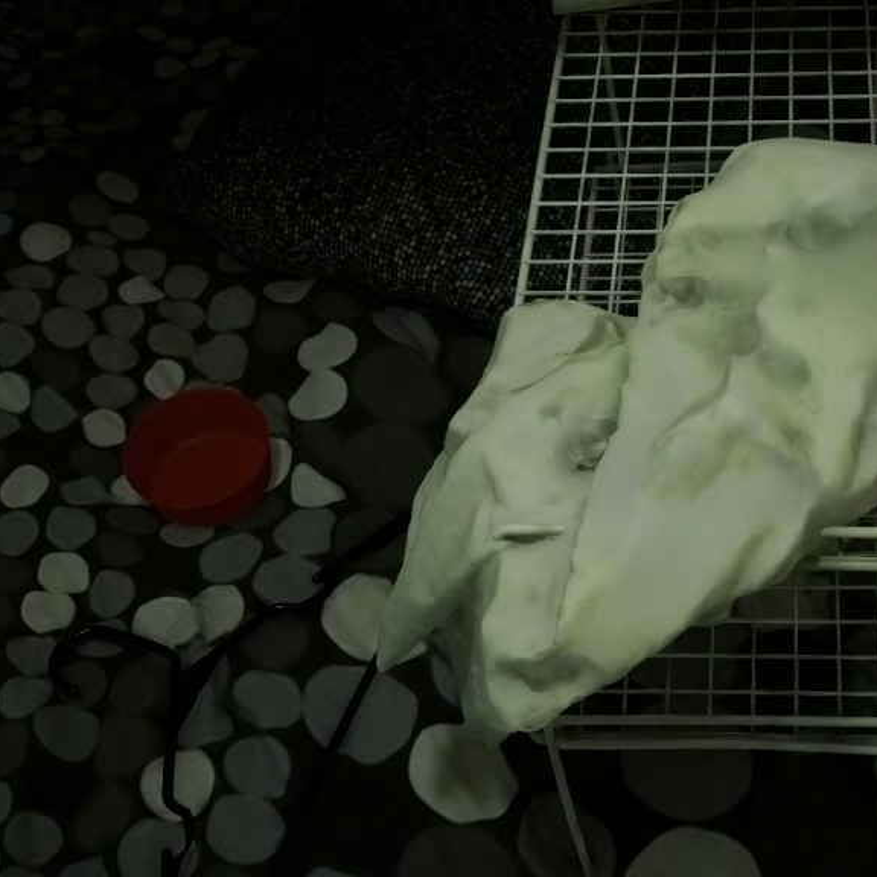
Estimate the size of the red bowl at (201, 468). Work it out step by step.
True size ~ 11.9 cm
Edges: (153, 505), (255, 403)
Size in the image = sqrt((255 - 153)**2 + (505 - 403)**2) = 144 px
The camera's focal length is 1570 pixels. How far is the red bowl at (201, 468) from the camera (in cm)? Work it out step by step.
Distance from the camera = focal length * true size / size in the image = 1570 * 11.9 / 144 = 129.7 cm
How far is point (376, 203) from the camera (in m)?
1.36
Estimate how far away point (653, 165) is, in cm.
132.0
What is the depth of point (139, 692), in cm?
114.6
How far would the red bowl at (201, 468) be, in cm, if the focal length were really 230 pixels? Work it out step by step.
Distance from the camera = focal length * true size / size in the image = 230 * 11.9 / 144 = 19.0 cm
